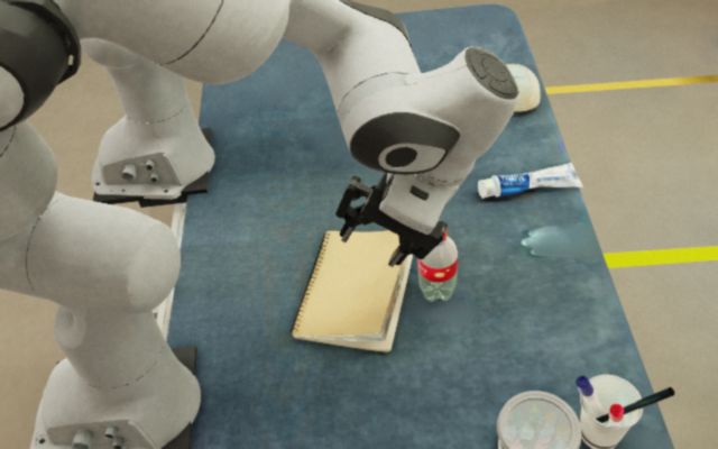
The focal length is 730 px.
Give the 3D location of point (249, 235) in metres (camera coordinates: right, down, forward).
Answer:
(-0.183, 0.018, 1.221)

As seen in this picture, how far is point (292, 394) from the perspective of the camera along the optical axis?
1012 mm

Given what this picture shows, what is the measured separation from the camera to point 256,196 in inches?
50.47

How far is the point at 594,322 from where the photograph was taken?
105.9 centimetres

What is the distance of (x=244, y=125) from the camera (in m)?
1.42

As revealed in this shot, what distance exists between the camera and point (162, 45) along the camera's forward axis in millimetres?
523

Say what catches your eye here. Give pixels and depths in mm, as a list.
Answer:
- black pen [671, 392]: 832 mm
- clear plastic bottle [435, 281]: 1051 mm

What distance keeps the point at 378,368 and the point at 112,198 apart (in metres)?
0.59

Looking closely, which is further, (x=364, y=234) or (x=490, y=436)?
(x=364, y=234)

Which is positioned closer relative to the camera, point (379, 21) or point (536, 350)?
point (379, 21)

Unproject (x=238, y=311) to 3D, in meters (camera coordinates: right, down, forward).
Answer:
(-0.185, 0.133, 1.115)

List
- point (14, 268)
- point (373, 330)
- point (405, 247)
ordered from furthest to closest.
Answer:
point (373, 330)
point (405, 247)
point (14, 268)

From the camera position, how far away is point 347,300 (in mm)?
1086

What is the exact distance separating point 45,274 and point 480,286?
63.9 centimetres

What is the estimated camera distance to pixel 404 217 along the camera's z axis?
0.79 m

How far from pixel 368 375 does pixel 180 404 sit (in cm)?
25.9

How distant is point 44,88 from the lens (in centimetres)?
47.1

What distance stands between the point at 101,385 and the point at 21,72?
516 millimetres
